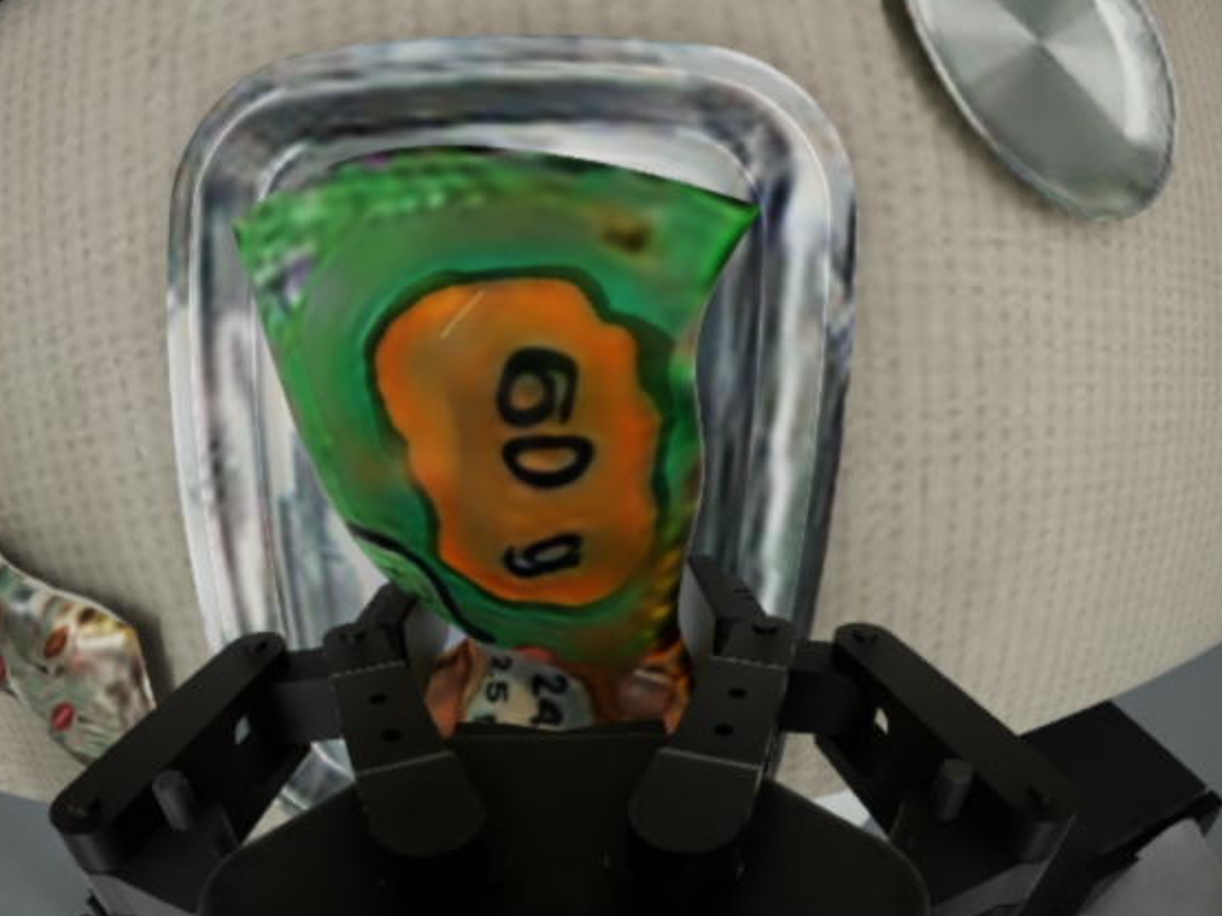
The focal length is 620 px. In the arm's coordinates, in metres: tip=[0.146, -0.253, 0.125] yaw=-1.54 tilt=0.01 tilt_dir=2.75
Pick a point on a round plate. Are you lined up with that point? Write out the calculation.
Round plate: at (1033, 80)
Where the gripper would land: (562, 547)
Offset right in the image ~ 0.170 m
Offset up in the image ~ 0.167 m
Image right, in the arm's axes = (cos(yaw), sin(yaw)) = (cos(-1.54), sin(-1.54)) = (0.031, -1.000)
Image up, in the arm's axes = (-sin(yaw), cos(yaw)) = (1.000, 0.031)
Move = offset right * image right + offset up * image up = 0.170 * (0.031, -1.000) + 0.167 * (1.000, 0.031) = (0.172, -0.165) m
Target = tip + move = (0.146, -0.253) + (0.172, -0.165) = (0.318, -0.418) m
Length of the move = sqrt(0.172**2 + (-0.165)**2) = 0.238 m
Lined up (within 0.02 m)? 0.238 >= 0.02, so no
